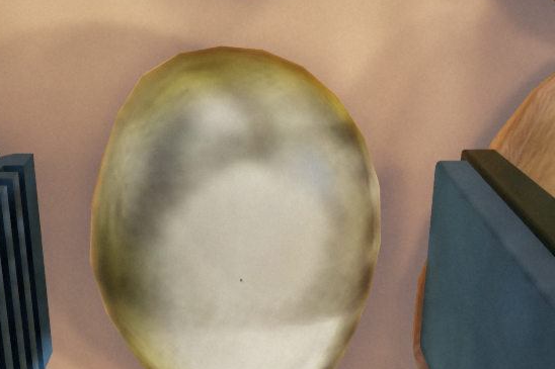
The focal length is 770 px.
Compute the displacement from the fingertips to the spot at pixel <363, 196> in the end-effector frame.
right by 0.6 inches, up by 0.2 inches, forward by 0.3 inches
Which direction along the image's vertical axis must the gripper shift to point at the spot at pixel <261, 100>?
up
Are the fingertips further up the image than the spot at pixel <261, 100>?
no
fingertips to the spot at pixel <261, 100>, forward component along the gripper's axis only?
about 0.2 inches
